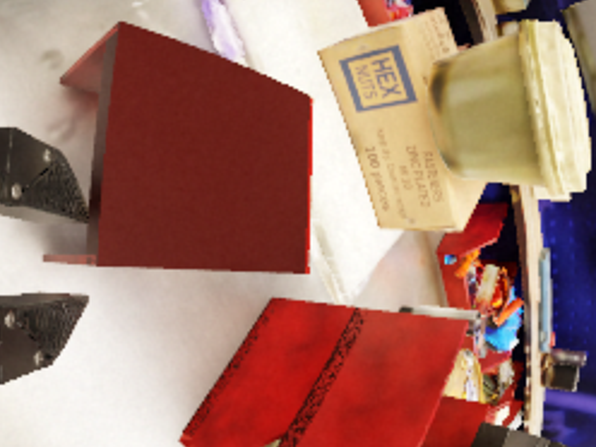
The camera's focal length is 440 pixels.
- From the camera, how far is the red parts bin at pixel (x=157, y=169)?
Options: 155 centimeters | 17 centimeters | 35 centimeters | 74 centimeters
- 17 centimeters
- distance from the red parts bin at pixel (x=157, y=169) to pixel (x=556, y=340)?
Options: 69 centimeters | 210 centimeters | 121 centimeters | 40 centimeters
- 69 centimeters
- Need depth of the lidded tub at pixel (x=498, y=104) from the camera.
Options: 90 centimeters | 40 centimeters | 60 centimeters | 27 centimeters
- 27 centimeters
- Is the cardboard box at pixel (x=395, y=169) further back in the scene than pixel (x=556, y=340)?
Options: Yes | No
- No
- distance camera pixel (x=349, y=229)
Options: 63 centimeters | 38 centimeters
- 38 centimeters
- So which is further, pixel (x=392, y=364) or pixel (x=279, y=3)?
Options: pixel (x=279, y=3) | pixel (x=392, y=364)
- pixel (x=279, y=3)
